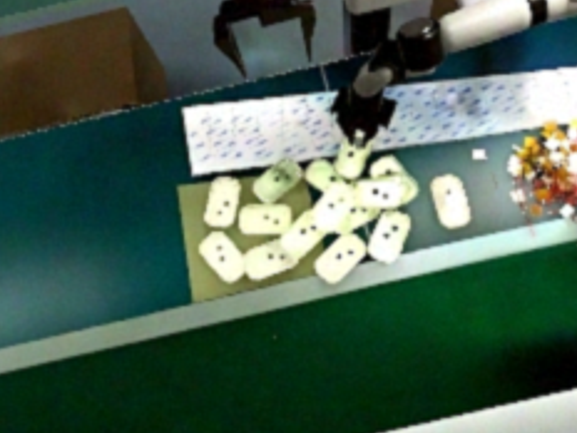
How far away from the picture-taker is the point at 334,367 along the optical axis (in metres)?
0.934

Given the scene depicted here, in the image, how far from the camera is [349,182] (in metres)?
1.022

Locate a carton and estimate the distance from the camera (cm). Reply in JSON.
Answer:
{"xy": [90, 60], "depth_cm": 164.5}

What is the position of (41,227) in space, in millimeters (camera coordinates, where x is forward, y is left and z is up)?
(1076, 485, -17)

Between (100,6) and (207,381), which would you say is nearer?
(207,381)

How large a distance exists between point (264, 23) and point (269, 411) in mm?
624

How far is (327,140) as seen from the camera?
104.7 cm

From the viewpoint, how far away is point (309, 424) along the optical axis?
914 mm

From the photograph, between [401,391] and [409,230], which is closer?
[401,391]

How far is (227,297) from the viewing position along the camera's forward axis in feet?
3.216

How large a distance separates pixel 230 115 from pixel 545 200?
625mm

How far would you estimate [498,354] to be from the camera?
0.908 meters

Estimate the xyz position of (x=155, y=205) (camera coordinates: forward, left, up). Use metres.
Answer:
(1.060, 0.259, 0.027)

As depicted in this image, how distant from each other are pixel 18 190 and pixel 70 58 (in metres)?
0.716

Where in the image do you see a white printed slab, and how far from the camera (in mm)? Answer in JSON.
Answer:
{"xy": [533, 98], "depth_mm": 1020}

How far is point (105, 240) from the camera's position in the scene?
3.450 ft

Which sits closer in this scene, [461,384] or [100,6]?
[461,384]

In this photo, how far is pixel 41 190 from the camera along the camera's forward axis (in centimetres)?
110.0

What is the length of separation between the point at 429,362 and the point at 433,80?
1.773ft
